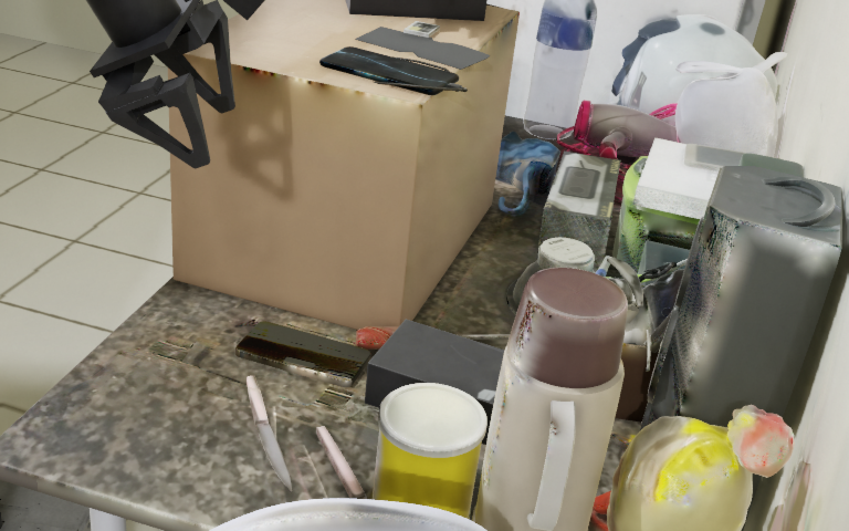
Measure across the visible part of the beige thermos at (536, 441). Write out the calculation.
True size: about 10.1 cm
Opposite edges: (488, 432), (605, 454)
Size in the image = sqrt((605 - 488)^2 + (454 - 432)^2) = 119 px
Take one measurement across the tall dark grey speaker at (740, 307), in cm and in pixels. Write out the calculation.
True size: about 12.2 cm
Opposite edges: (678, 289), (814, 330)
Size in the image = sqrt((814 - 678)^2 + (330 - 289)^2) = 142 px
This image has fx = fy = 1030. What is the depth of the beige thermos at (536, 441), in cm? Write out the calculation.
Distance from the camera = focal length * true size / size in the image = 1030 * 10.1 / 119 = 87.4 cm
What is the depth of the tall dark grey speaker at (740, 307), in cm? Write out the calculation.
Distance from the camera = focal length * true size / size in the image = 1030 * 12.2 / 142 = 88.5 cm
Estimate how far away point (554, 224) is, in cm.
140.4
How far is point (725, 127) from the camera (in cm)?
156.3
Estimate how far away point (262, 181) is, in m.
1.21
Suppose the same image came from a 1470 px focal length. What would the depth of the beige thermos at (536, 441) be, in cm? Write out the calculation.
Distance from the camera = focal length * true size / size in the image = 1470 * 10.1 / 119 = 124.8 cm
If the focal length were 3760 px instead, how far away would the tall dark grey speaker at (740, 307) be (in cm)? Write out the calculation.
Distance from the camera = focal length * true size / size in the image = 3760 * 12.2 / 142 = 323.0 cm
